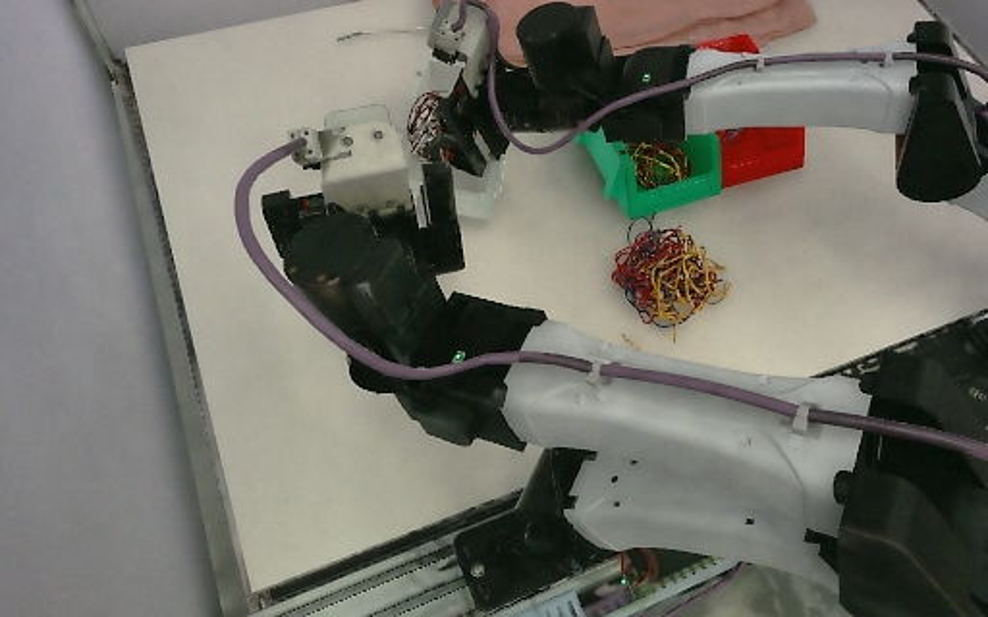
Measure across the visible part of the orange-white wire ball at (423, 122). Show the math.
Physical size ≈ 7.2 cm
Opposite edges: (416, 158), (430, 92)
Size in the image = √((430 - 416)² + (158 - 92)²) = 67 px
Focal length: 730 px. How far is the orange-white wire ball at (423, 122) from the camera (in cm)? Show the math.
Distance = focal length · physical size / size in the image = 730 · 7.2 / 67 = 78.4 cm
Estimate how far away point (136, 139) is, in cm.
88.8
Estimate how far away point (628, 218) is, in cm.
86.7
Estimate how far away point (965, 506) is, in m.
0.343
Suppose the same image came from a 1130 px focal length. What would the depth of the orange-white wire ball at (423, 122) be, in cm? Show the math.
Distance = focal length · physical size / size in the image = 1130 · 7.2 / 67 = 121.4 cm
